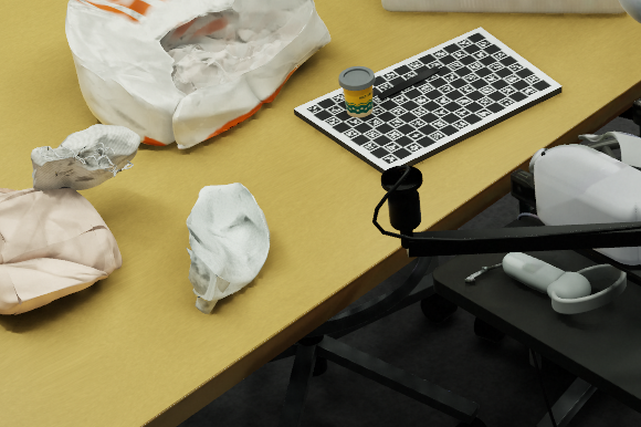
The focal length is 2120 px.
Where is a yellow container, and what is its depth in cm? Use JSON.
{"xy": [359, 83], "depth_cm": 283.5}
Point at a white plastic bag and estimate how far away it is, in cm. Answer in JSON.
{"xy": [229, 63], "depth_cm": 298.8}
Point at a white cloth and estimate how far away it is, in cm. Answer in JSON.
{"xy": [232, 225], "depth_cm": 267.0}
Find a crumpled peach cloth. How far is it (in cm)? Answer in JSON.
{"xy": [52, 235], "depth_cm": 261.3}
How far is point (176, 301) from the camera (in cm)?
260.4
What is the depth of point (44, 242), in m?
2.606
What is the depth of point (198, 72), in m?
2.974
